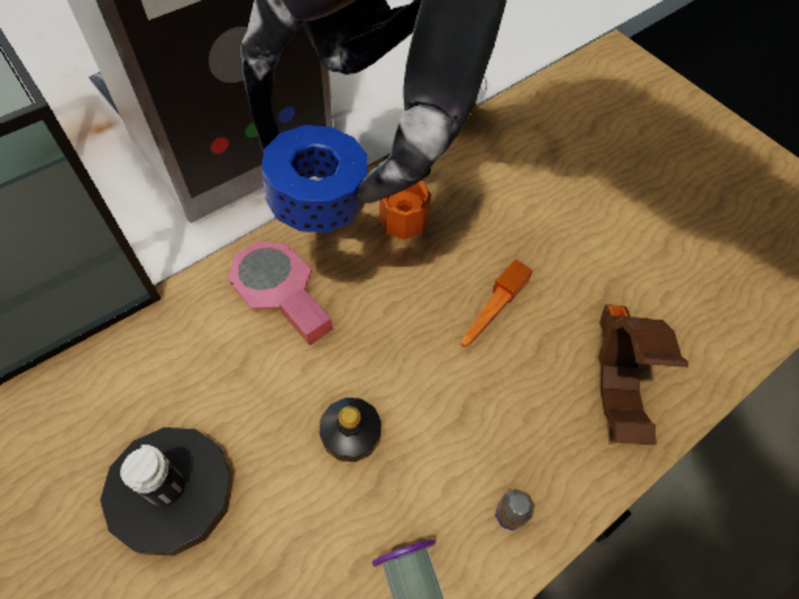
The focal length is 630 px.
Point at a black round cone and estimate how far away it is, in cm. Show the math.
Pixel: (356, 432)
Opposite edges: (350, 398), (350, 461)
Apparent size = 461 - 398 = 63 px
Physical size ~ 3.5 cm
Distance from the camera = focal length * physical size / apparent size = 630 * 3.5 / 63 = 35.0 cm
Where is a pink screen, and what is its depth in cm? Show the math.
Pixel: (266, 265)
Opposite edges: (263, 308), (312, 268)
Apparent size = sqrt((312 - 263)**2 + (308 - 268)**2) = 63 px
Physical size ~ 4.1 cm
Distance from the camera = focal length * physical size / apparent size = 630 * 4.1 / 63 = 41.0 cm
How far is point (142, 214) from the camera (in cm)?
43.2
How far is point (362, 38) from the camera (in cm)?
27.1
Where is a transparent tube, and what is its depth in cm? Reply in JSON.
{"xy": [404, 579], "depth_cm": 29.6}
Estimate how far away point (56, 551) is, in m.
0.322
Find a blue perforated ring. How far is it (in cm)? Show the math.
Pixel: (294, 203)
Opposite edges: (314, 126), (314, 232)
Apparent size = 232 - 126 = 106 px
Physical size ~ 5.2 cm
Distance from the camera = focal length * physical size / apparent size = 630 * 5.2 / 106 = 30.9 cm
